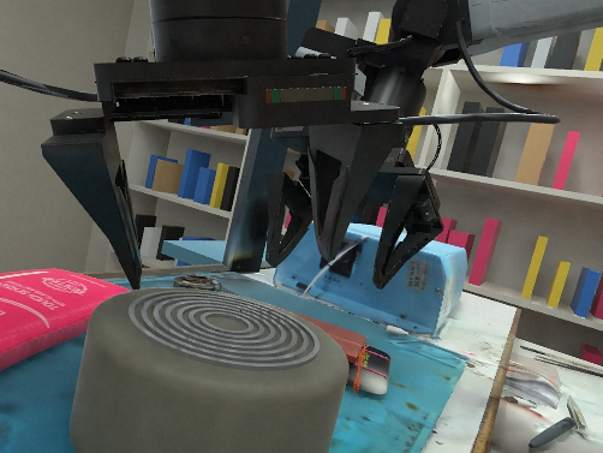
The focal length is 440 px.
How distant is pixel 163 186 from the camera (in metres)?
2.10

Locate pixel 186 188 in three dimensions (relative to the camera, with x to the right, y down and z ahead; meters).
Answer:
(-0.549, -0.183, 2.047)

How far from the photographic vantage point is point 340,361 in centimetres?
20.2

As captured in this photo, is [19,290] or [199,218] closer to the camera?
[19,290]

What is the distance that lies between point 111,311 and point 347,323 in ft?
1.03

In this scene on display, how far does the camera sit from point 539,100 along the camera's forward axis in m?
1.52

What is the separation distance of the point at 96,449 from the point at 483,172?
1.43m

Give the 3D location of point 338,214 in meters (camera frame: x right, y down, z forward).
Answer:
(0.018, -0.006, 0.214)

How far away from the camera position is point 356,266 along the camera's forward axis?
20.36 inches

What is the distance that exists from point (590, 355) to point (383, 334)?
3.777 ft

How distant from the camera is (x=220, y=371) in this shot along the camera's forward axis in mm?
160

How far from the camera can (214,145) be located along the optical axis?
2.17m

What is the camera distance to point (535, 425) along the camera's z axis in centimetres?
46.0

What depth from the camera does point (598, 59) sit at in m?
1.30

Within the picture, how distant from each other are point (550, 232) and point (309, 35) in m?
1.37

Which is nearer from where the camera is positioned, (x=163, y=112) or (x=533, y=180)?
(x=163, y=112)

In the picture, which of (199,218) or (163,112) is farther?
(199,218)
